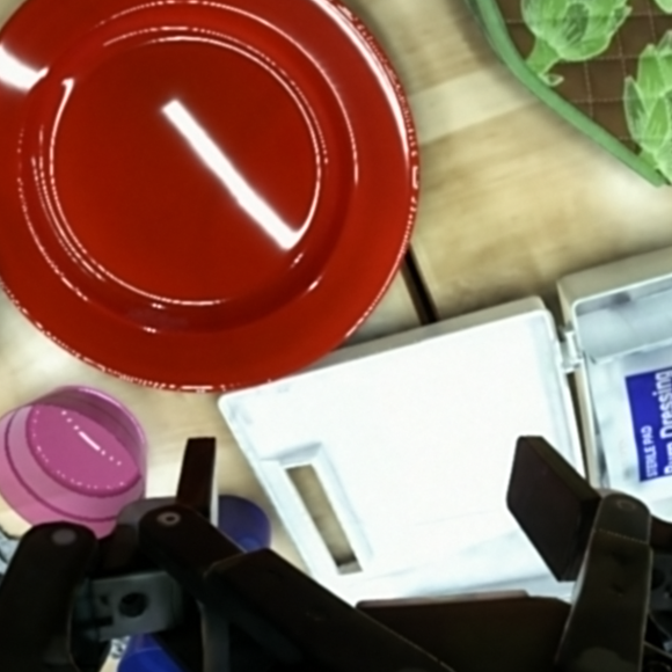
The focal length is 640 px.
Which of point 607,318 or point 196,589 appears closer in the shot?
point 196,589

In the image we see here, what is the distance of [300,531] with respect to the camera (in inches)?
17.40

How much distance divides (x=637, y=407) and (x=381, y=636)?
329mm

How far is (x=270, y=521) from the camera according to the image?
0.453m

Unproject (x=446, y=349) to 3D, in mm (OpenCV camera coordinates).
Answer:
(66, 7, 379)

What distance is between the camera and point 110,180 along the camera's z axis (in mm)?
345

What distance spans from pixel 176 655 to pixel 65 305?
0.306 meters

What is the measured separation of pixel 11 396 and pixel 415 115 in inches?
13.11

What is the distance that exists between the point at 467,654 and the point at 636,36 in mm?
313

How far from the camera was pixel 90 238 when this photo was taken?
0.362m

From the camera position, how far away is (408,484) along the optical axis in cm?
43.1

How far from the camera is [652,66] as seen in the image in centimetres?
28.7

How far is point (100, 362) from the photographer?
1.229 ft

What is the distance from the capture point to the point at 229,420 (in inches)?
15.69

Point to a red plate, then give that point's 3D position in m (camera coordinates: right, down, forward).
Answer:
[151, 115], at (-0.098, -0.124, 0.329)

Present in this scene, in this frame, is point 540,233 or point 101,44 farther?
point 540,233

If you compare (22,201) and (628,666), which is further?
(22,201)

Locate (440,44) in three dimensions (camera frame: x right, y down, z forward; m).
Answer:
(0.059, -0.153, 0.314)
